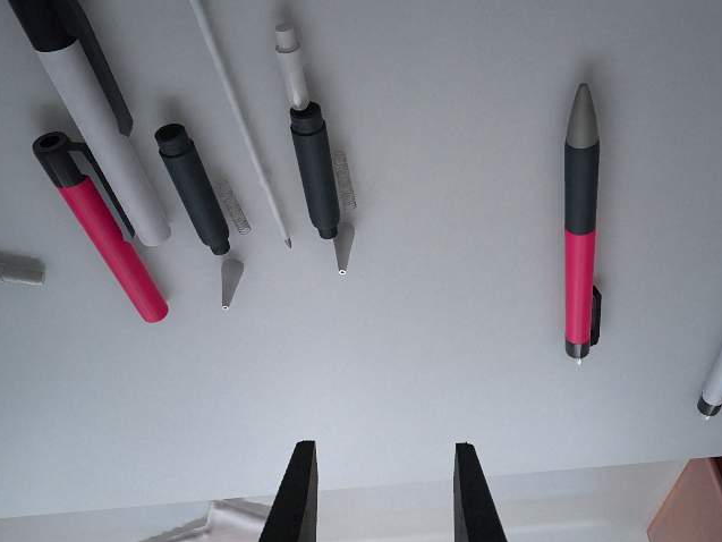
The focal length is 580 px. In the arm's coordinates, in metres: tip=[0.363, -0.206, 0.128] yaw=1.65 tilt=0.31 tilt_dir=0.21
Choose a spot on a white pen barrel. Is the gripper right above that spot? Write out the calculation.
White pen barrel: pixel (58, 45)
Where the gripper would land: (376, 169)
Offset right in the image ~ -0.074 m
Offset up in the image ~ 0.046 m
Image right, in the arm's axes = (cos(yaw), sin(yaw)) = (cos(1.65), sin(1.65)) = (-0.079, 0.997)
Image up, in the arm's axes = (-sin(yaw), cos(yaw)) = (-0.997, -0.079)
Move = offset right * image right + offset up * image up = -0.074 * (-0.079, 0.997) + 0.046 * (-0.997, -0.079) = (-0.040, -0.077) m
Target = tip + move = (0.363, -0.206) + (-0.040, -0.077) = (0.323, -0.283) m
Distance to move = sqrt((-0.040)**2 + (-0.077)**2) = 0.087 m
Lined up (within 0.02 m)? 0.087 >= 0.02, so no
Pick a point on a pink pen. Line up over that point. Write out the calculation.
Pink pen: pixel (583, 125)
Where the gripper would land: (376, 169)
Offset right in the image ~ 0.056 m
Offset up in the image ~ 0.021 m
Image right, in the arm's axes = (cos(yaw), sin(yaw)) = (cos(1.65), sin(1.65)) = (-0.079, 0.997)
Image up, in the arm's axes = (-sin(yaw), cos(yaw)) = (-0.997, -0.079)
Move = offset right * image right + offset up * image up = 0.056 * (-0.079, 0.997) + 0.021 * (-0.997, -0.079) = (-0.025, 0.054) m
Target = tip + move = (0.363, -0.206) + (-0.025, 0.054) = (0.338, -0.152) m
Distance to move = sqrt((-0.025)**2 + 0.054**2) = 0.060 m
Lined up before moving (within 0.02 m)? 0.060 >= 0.02, so no
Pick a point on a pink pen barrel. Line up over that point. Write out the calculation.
Pink pen barrel: pixel (130, 273)
Where the gripper would land: (376, 169)
Offset right in the image ~ -0.084 m
Offset up in the image ~ -0.035 m
Image right, in the arm's axes = (cos(yaw), sin(yaw)) = (cos(1.65), sin(1.65)) = (-0.079, 0.997)
Image up, in the arm's axes = (-sin(yaw), cos(yaw)) = (-0.997, -0.079)
Move = offset right * image right + offset up * image up = -0.084 * (-0.079, 0.997) + (-0.035) * (-0.997, -0.079) = (0.042, -0.081) m
Target = tip + move = (0.363, -0.206) + (0.042, -0.081) = (0.405, -0.287) m
Distance to move = sqrt(0.042**2 + (-0.081)**2) = 0.091 m
Lined up before moving (within 0.02 m)? 0.091 >= 0.02, so no
